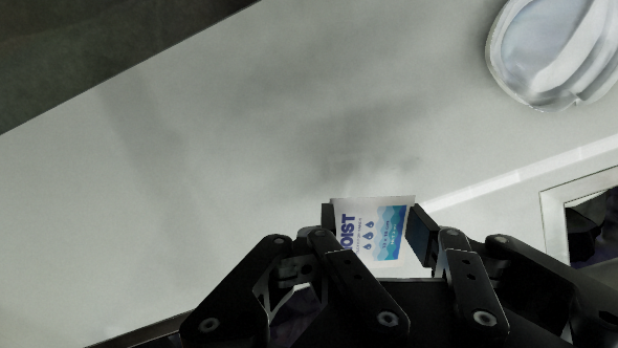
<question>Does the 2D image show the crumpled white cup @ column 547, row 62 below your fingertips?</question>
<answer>no</answer>
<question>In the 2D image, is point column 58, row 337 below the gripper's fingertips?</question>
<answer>yes</answer>
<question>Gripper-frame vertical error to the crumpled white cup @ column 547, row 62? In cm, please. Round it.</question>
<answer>up by 9</answer>
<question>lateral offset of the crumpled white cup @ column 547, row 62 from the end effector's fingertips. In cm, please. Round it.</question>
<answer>right by 11</answer>
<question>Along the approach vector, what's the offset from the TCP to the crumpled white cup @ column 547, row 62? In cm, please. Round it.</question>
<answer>3</answer>
